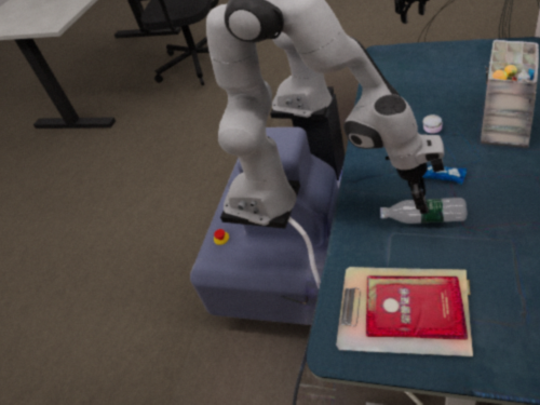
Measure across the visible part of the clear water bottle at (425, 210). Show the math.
True span ≈ 20.8 cm
Edge pixels: (386, 213), (466, 208)
Span in the image = sqrt((466 - 386)^2 + (213 - 208)^2) = 80 px
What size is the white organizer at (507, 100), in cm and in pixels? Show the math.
True span ≈ 31.9 cm
Edge pixels: (505, 145), (516, 41)
Span in the image = sqrt((516 - 505)^2 + (145 - 41)^2) = 105 px
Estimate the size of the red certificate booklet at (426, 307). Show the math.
True span ≈ 22.3 cm
Edge pixels: (366, 306), (463, 308)
Span in the image = sqrt((463 - 366)^2 + (308 - 306)^2) = 97 px
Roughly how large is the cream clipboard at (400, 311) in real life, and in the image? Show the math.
True span ≈ 29.6 cm
Edge pixels: (340, 310), (468, 313)
Span in the image = sqrt((468 - 340)^2 + (313 - 310)^2) = 128 px
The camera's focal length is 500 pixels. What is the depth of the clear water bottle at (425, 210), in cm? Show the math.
Depth = focal length * true span / span in the image = 500 * 20.8 / 80 = 130.0 cm
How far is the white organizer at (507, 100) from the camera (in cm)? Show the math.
Depth = focal length * true span / span in the image = 500 * 31.9 / 105 = 151.9 cm
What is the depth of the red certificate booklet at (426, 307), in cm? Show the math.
Depth = focal length * true span / span in the image = 500 * 22.3 / 97 = 114.9 cm
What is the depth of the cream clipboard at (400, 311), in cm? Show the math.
Depth = focal length * true span / span in the image = 500 * 29.6 / 128 = 115.6 cm
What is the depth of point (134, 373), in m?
1.962
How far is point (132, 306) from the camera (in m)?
2.200
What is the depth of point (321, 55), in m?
1.064
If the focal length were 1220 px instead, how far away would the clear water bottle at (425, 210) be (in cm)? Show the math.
Depth = focal length * true span / span in the image = 1220 * 20.8 / 80 = 317.2 cm
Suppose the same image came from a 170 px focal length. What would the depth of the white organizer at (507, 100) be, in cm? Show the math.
Depth = focal length * true span / span in the image = 170 * 31.9 / 105 = 51.6 cm
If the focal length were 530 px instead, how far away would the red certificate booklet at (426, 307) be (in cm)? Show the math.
Depth = focal length * true span / span in the image = 530 * 22.3 / 97 = 121.8 cm
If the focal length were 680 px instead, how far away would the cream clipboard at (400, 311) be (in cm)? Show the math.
Depth = focal length * true span / span in the image = 680 * 29.6 / 128 = 157.2 cm
